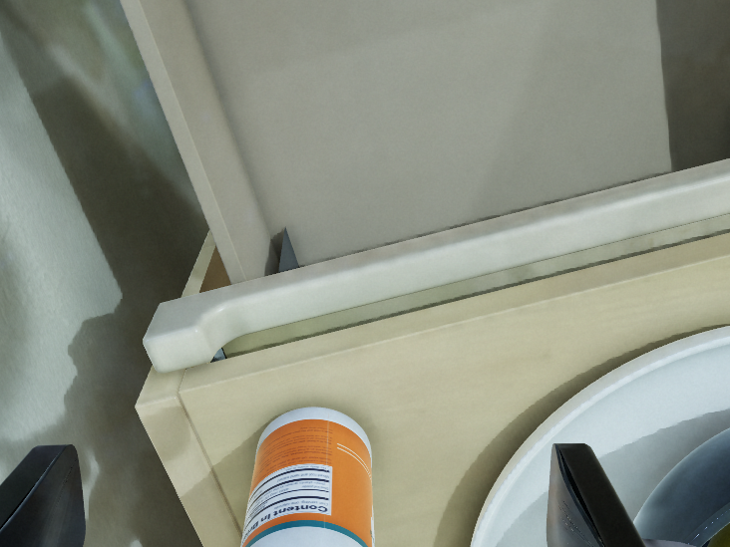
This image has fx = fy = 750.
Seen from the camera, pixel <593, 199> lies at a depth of 330 mm.
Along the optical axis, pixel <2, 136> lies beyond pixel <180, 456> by 119 mm.
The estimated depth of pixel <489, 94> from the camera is 440 mm.
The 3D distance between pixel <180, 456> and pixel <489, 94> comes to 266 mm.
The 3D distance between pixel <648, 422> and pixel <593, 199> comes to 100 mm.
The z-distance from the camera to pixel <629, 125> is 452 mm.
